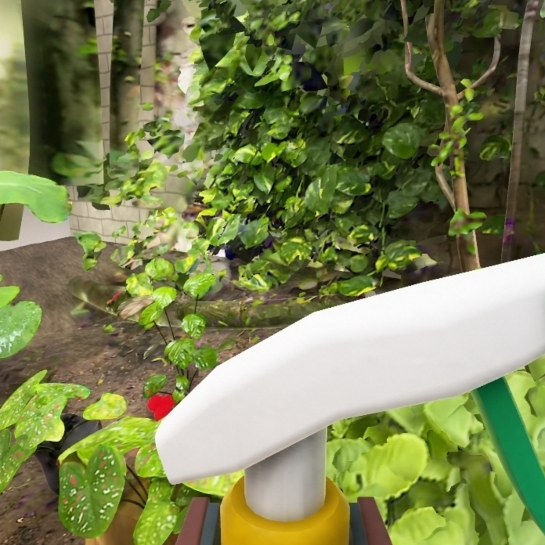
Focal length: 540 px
Let me know the depth of the surface at (254,387).
I'd say 10.0 cm.
What distance is there between the potted plant near (37,427) and the surface at (192,394)?
It comes to 74.4 cm.
The surface at (245,531) — depth?
Its depth is about 11.1 cm.
The surface at (384,272) or the potted plant near (37,427): which one is farther away from the camera?
The surface at (384,272), it's more distant.
